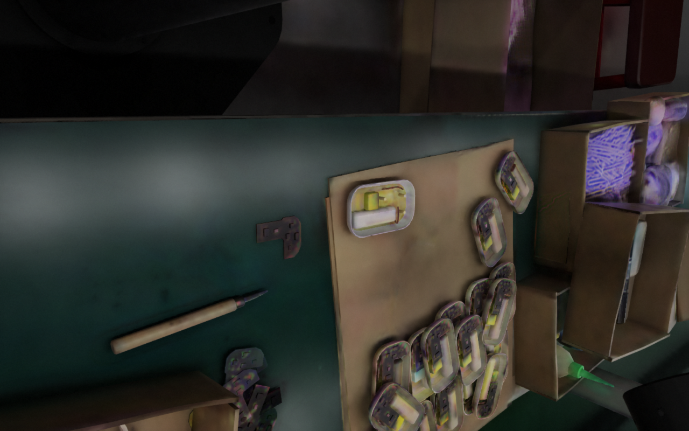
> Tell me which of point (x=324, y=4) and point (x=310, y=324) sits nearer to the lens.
Point (x=310, y=324).
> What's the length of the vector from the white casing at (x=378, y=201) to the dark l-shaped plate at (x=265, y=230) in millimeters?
123 mm.
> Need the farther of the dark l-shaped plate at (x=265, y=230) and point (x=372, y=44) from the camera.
Point (x=372, y=44).
